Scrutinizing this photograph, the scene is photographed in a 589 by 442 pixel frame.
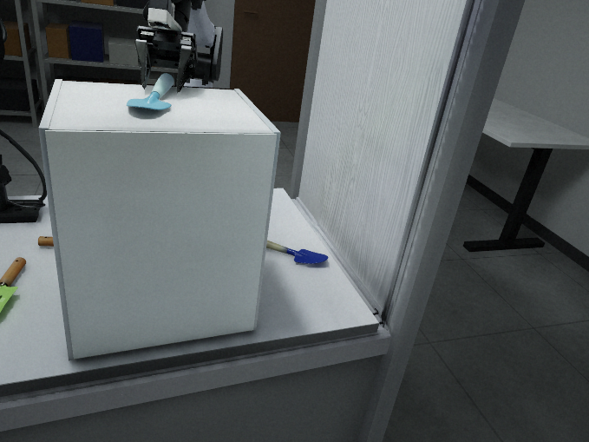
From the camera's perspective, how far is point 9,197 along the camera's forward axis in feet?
3.95

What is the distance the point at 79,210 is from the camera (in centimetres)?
64.3

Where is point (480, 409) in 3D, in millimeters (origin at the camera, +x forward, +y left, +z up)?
(1714, -711, -721)

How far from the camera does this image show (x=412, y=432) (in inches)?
62.69

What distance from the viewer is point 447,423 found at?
1.64 metres

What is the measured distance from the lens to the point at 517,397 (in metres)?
1.79

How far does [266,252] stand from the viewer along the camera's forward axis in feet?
3.71

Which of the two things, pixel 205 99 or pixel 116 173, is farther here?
pixel 205 99

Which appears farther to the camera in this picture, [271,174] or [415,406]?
[415,406]

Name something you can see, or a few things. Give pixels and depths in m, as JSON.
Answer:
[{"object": "light blue trowel", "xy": [149, 102], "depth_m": 0.713}, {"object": "dark blue trowel", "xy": [311, 258], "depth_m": 1.110}, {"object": "green hand fork", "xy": [3, 289], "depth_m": 0.880}]

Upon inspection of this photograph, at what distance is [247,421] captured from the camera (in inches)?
37.53

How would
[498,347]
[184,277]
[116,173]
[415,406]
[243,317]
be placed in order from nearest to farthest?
[116,173] < [184,277] < [243,317] < [415,406] < [498,347]

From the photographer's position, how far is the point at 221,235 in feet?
2.44

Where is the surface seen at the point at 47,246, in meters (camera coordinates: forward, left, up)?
(1.039, 0.559, -0.057)

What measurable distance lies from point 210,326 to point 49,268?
399mm

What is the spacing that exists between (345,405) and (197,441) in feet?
1.11

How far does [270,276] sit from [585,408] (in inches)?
61.36
